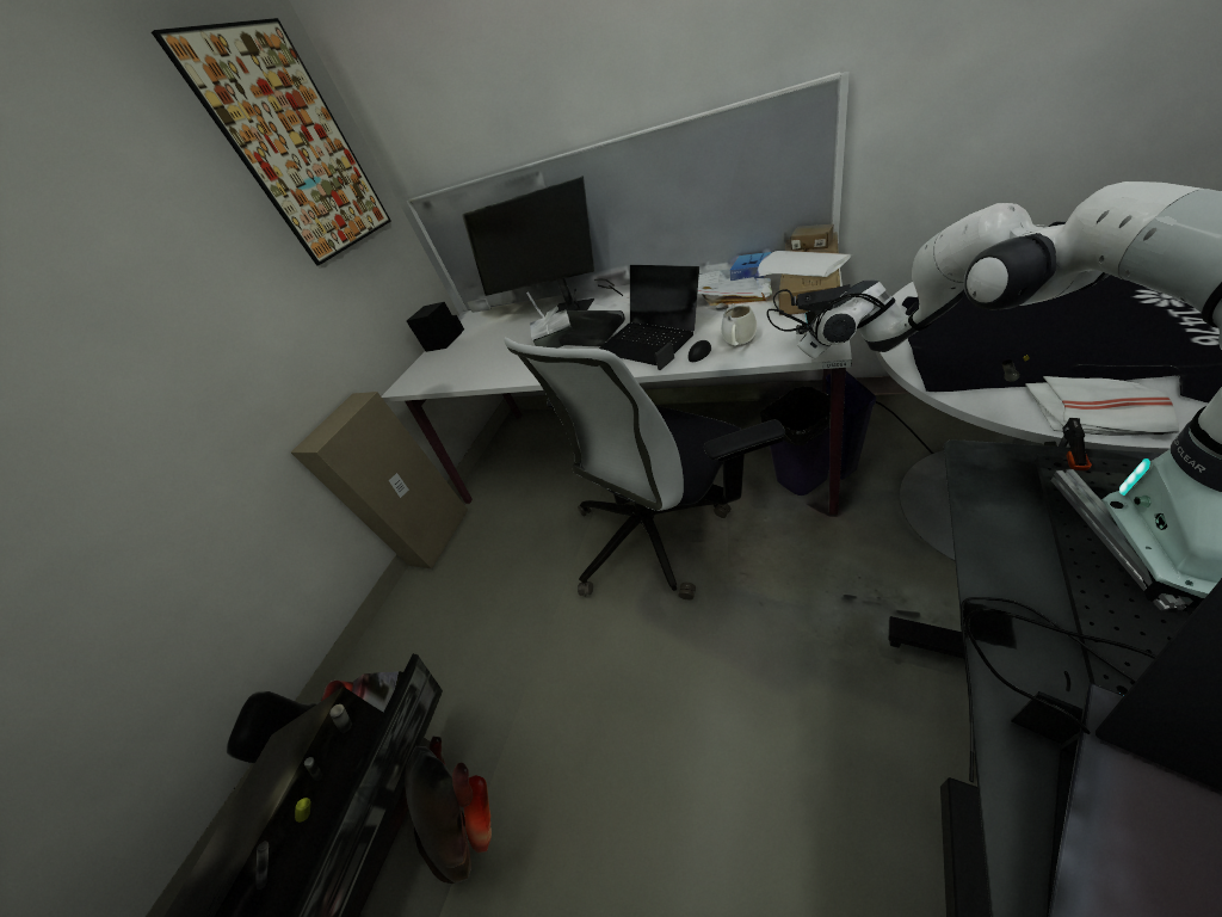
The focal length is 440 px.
- How long is the carton at pixel (366, 453), in feet?
- 2.6 ft.
- Please report the distance between the lens and the white folded cloth. In feet, please.
- 3.0 ft.
- how far away is the carton at pixel (366, 453) from the camera in this shot
In feet, please.
- 6.0 ft.
- Pick the farther one: the laptop at pixel (659, 306) or the desk chair.
- The laptop.
